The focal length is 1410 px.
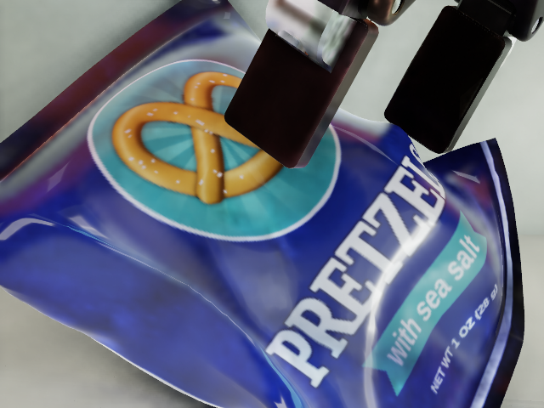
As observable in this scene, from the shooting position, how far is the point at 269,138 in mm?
317

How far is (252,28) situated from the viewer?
43.6 cm

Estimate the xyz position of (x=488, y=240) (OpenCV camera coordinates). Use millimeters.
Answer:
(56, 10, 364)

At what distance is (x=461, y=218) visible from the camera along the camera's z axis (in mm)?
360

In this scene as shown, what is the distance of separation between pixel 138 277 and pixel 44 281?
0.02 metres

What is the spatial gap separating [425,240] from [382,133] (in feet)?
0.12

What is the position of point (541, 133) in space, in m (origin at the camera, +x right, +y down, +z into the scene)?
(0.092, -0.024, 0.482)

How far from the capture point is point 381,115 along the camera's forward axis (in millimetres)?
461

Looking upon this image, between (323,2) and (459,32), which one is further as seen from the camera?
(459,32)

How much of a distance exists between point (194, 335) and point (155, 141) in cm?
4.8

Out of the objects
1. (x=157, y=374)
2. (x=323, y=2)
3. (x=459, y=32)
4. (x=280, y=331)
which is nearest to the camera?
(x=323, y=2)

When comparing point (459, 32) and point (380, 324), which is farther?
point (459, 32)

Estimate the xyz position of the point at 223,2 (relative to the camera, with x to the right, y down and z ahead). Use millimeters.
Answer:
(-14, -60, 426)

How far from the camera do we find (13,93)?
420mm

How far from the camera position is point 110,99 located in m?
0.36

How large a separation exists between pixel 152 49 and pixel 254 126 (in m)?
0.10

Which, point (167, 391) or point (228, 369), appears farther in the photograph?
point (167, 391)

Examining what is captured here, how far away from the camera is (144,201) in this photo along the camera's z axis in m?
0.34

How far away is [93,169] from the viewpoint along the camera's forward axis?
0.34 m

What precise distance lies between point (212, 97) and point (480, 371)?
0.319 feet

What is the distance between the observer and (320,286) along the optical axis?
0.34 m

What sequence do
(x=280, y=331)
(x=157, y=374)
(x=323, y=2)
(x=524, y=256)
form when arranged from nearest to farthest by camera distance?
1. (x=323, y=2)
2. (x=280, y=331)
3. (x=157, y=374)
4. (x=524, y=256)
